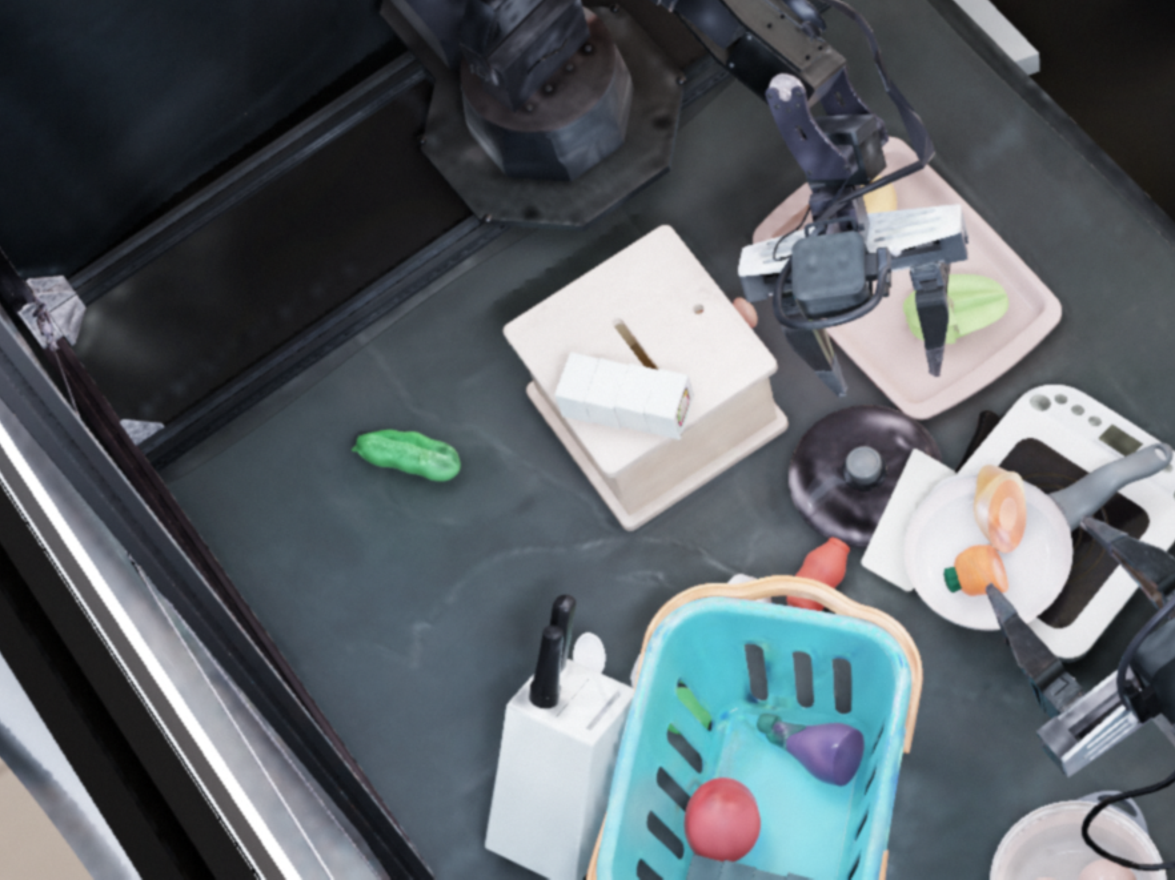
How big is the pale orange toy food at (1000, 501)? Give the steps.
True size: about 5.6 cm
Edges: (995, 548), (1004, 470)
Size in pixels = sqrt((1004 - 995)^2 + (548 - 470)^2) = 79 px
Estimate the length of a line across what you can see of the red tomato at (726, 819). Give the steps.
True size: about 5.2 cm
Edges: (685, 819), (760, 819)
Size in pixels = 760 - 685 = 75 px
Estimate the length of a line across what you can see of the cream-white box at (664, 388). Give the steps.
True size: about 18.2 cm
Edges: (587, 271), (720, 473)
Size in pixels = sqrt((720 - 587)^2 + (473 - 271)^2) = 242 px
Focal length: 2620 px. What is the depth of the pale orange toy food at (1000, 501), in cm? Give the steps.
Depth = focal length * true size / size in pixels = 2620 * 5.6 / 79 = 185.7 cm
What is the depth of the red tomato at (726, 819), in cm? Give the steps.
Depth = focal length * true size / size in pixels = 2620 * 5.2 / 75 = 181.7 cm
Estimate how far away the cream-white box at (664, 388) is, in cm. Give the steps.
Depth = focal length * true size / size in pixels = 2620 * 18.2 / 242 = 197.0 cm
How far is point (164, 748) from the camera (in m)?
0.54
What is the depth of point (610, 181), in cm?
207.0
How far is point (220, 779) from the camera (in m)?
0.56
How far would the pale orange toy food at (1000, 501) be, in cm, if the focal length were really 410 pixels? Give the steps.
Depth = focal length * true size / size in pixels = 410 * 5.6 / 79 = 29.1 cm
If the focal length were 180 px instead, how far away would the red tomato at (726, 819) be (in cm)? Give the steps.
Depth = focal length * true size / size in pixels = 180 * 5.2 / 75 = 12.5 cm
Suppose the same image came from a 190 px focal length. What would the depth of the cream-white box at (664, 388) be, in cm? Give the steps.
Depth = focal length * true size / size in pixels = 190 * 18.2 / 242 = 14.3 cm
